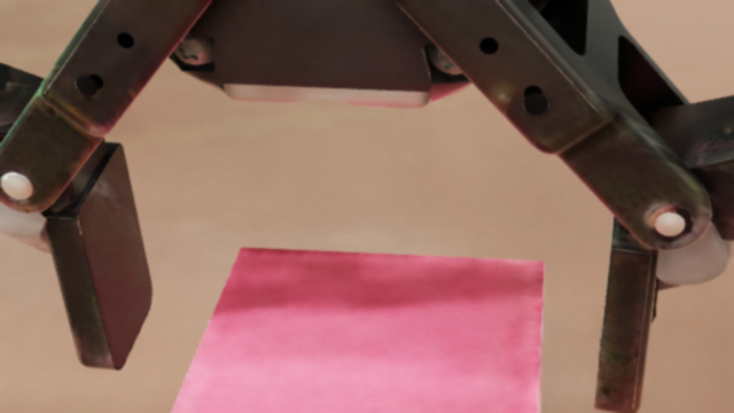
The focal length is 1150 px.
From this vantage point, how far off is the spot at (225,157) in mm? Reply in plain English. -> Roughly 376 mm from the viewpoint.
From this vantage point, how far off is the spot at (685,124) in mm? Reply in plain English. -> Roughly 171 mm from the viewpoint.
From this vantage point, how far off is the spot at (179,6) in mm? Reply in plain English. -> Roughly 152 mm from the viewpoint.
From this vantage point, how far off is the spot at (685,266) in mm? Reply in plain English. -> Roughly 172 mm from the viewpoint.
From this vantage point, how far off is the spot at (377,366) in mm? Reply in plain English. -> Roughly 196 mm from the viewpoint.
From this vantage point, how far off is the spot at (487,117) in mm? Reply in plain English. -> Roughly 388 mm from the viewpoint.
please estimate depth for the spot at (210,130)
Give it in mm. Reply in plain English. -> I'd say 392 mm.
